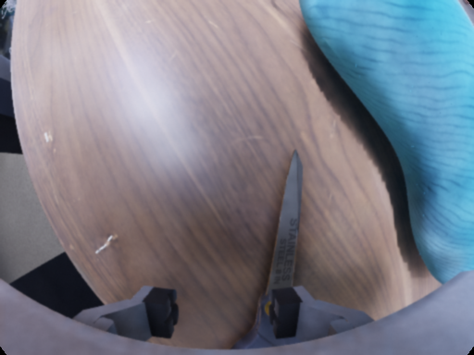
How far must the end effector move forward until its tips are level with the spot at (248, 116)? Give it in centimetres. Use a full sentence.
Measured along the approach axis, the fingertips are short of the spot at (248, 116) by 2.3 cm.
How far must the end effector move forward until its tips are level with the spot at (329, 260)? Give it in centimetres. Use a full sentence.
Measured along the approach axis, the fingertips are short of the spot at (329, 260) by 3.7 cm.
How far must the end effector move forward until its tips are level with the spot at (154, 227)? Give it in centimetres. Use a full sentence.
Measured along the approach axis, the fingertips are short of the spot at (154, 227) by 2.6 cm.
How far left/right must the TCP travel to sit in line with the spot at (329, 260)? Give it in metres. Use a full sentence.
Seen from the wrist camera, the spot at (329, 260) is offset from the fingertips by 0.071 m right.
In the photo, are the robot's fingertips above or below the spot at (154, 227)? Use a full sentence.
The robot's fingertips appear below the spot at (154, 227) in the photo.
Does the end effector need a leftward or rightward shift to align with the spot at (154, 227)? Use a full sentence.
Relative to the end effector, the spot at (154, 227) falls on the left.
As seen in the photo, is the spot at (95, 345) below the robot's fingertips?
Yes.
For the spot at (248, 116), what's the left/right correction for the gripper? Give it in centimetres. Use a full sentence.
The lateral shift required before the jaws line up with the spot at (248, 116) is 1.4 cm right.
